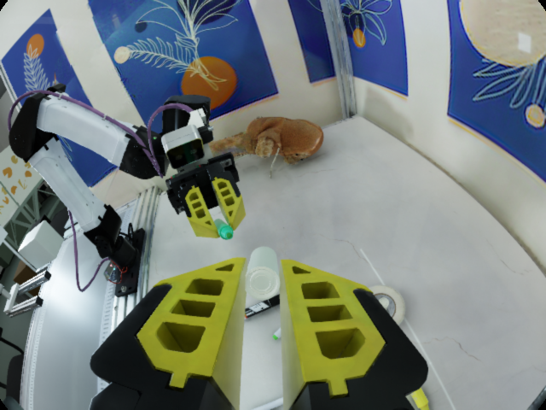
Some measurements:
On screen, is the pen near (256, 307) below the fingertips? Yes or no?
Yes.
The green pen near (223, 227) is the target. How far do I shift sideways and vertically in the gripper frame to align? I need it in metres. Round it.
You'd move 0.05 m left and 0.07 m down.
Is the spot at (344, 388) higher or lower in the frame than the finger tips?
The spot at (344, 388) is lower in the frame.
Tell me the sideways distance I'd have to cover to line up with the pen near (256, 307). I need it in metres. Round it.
Best guess: 0.02 m left.
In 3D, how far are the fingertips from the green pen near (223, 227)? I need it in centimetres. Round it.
Approximately 15 cm.
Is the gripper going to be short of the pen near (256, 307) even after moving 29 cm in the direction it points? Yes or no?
no
